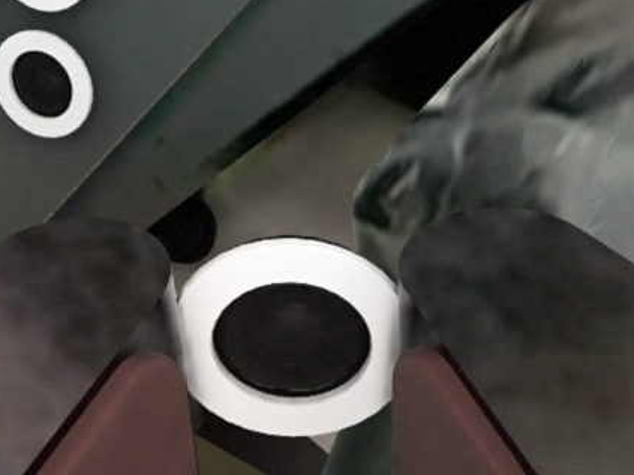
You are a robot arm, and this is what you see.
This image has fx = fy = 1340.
1. Find the distance between the surface at (627, 62) and the camera.
(A) 26.5 cm (B) 54.6 cm
A
2. Is the distance from the camera to the surface at (197, 333) smaller than the distance from the camera to the surface at (624, 379)?
(A) No (B) Yes
A
3. How far back from the lens is the surface at (41, 2)?
(A) 63.7 cm (B) 31.4 cm
B
4. Need depth of the surface at (489, 412) from the camera.
(A) 11.6 cm (B) 23.5 cm
A
5. Next: the surface at (573, 32) or the surface at (38, 204), which is closer to the camera?
(A) the surface at (38, 204) (B) the surface at (573, 32)
B
